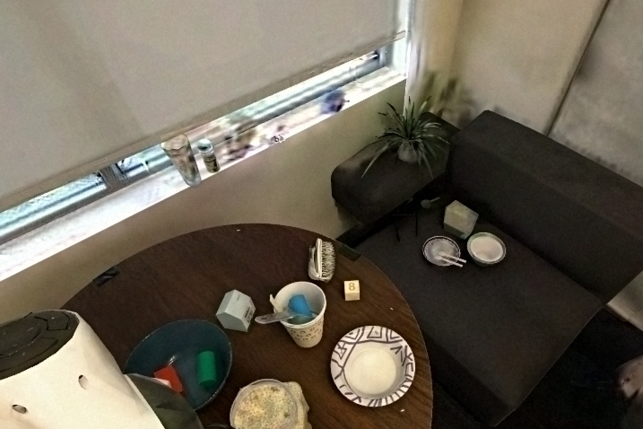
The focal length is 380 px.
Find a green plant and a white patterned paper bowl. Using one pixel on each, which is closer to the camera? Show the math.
Green plant: at (405, 147), depth ≈ 173.7 cm
White patterned paper bowl: at (374, 361), depth ≈ 71.6 cm
Compare the depths: 71.6 < 173.7
Closer to the camera: white patterned paper bowl
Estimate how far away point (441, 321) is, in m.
1.57
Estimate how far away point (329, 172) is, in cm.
175.5
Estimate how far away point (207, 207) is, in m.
1.39
